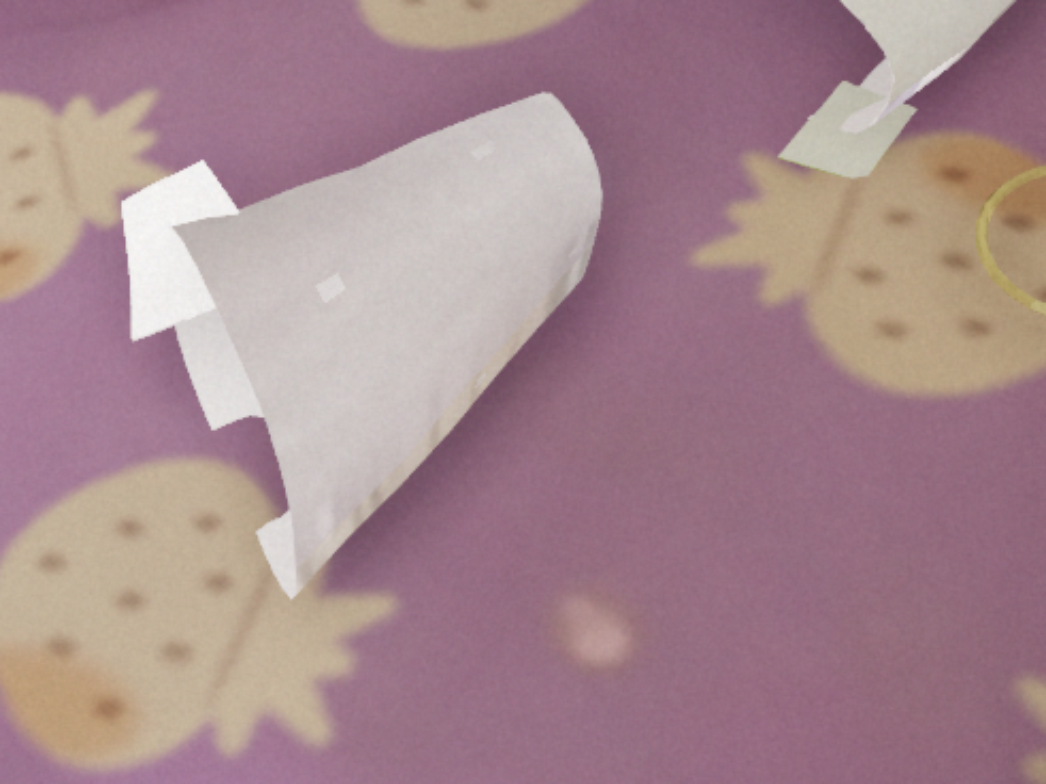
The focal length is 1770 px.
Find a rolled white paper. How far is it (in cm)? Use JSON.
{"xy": [318, 333], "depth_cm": 18.8}
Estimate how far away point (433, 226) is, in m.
0.197
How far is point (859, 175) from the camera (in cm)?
22.5
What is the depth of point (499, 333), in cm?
20.1
